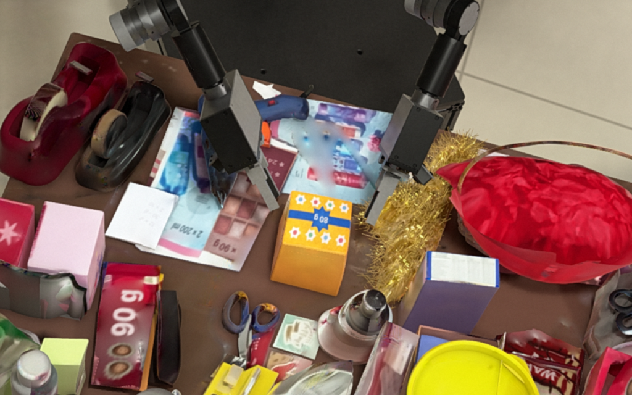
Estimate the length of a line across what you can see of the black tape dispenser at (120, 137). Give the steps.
True size ≈ 18.4 cm
Endpoints: (88, 188), (155, 85)
Size in the image = √((155 - 88)² + (188 - 85)²) = 123 px
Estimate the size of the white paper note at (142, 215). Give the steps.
True size ≈ 7.3 cm
Endpoints: (118, 205), (164, 226)
Size in the image = √((164 - 118)² + (226 - 205)²) = 51 px
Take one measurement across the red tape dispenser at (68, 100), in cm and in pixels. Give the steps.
True size ≈ 23.3 cm
Endpoints: (7, 175), (110, 51)
Size in the image = √((110 - 7)² + (175 - 51)²) = 161 px
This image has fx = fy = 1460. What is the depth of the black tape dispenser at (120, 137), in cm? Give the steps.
Distance = focal length × true size / size in the image = 1460 × 18.4 / 123 = 218.4 cm
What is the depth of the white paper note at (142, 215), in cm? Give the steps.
Distance = focal length × true size / size in the image = 1460 × 7.3 / 51 = 209.0 cm
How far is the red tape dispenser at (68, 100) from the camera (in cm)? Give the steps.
Distance = focal length × true size / size in the image = 1460 × 23.3 / 161 = 211.3 cm
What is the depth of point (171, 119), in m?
2.16
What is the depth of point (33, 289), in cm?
191.2
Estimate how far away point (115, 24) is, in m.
1.86
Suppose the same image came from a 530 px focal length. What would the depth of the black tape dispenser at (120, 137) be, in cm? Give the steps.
Distance = focal length × true size / size in the image = 530 × 18.4 / 123 = 79.3 cm
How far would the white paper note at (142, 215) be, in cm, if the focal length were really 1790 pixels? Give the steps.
Distance = focal length × true size / size in the image = 1790 × 7.3 / 51 = 256.2 cm
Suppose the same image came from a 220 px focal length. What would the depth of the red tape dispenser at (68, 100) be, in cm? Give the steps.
Distance = focal length × true size / size in the image = 220 × 23.3 / 161 = 31.8 cm
